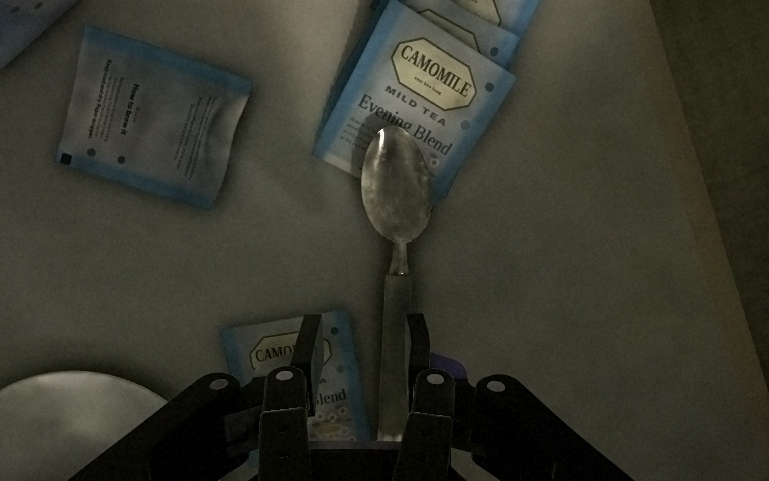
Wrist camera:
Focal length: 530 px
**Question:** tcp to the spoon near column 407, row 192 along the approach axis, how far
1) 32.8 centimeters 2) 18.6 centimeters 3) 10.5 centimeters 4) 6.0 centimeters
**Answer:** 4) 6.0 centimeters

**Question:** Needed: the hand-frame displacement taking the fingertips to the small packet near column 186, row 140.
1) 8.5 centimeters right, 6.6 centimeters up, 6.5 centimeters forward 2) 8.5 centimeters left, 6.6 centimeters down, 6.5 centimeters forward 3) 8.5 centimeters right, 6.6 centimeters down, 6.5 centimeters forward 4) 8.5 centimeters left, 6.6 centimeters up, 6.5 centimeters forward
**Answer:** 4) 8.5 centimeters left, 6.6 centimeters up, 6.5 centimeters forward

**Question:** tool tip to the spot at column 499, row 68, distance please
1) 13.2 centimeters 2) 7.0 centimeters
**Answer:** 1) 13.2 centimeters

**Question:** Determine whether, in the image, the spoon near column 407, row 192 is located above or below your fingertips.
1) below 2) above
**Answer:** 2) above

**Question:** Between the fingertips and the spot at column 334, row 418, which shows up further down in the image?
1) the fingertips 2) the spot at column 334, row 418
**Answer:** 2) the spot at column 334, row 418

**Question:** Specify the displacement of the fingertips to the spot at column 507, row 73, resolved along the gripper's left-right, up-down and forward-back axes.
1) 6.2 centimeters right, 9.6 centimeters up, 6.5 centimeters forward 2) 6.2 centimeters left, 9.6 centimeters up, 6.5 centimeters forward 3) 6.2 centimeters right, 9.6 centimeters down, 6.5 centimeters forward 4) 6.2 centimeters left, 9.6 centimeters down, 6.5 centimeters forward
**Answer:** 1) 6.2 centimeters right, 9.6 centimeters up, 6.5 centimeters forward

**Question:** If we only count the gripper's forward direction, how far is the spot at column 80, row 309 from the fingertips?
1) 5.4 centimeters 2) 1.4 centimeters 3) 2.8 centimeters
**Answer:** 1) 5.4 centimeters

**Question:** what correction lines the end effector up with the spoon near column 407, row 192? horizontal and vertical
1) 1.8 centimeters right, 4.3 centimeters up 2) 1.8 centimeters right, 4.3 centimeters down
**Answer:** 1) 1.8 centimeters right, 4.3 centimeters up

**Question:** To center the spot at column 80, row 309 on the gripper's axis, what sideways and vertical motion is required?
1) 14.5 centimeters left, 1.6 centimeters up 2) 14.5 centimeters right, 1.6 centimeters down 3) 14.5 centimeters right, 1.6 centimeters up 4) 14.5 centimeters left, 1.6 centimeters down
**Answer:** 4) 14.5 centimeters left, 1.6 centimeters down

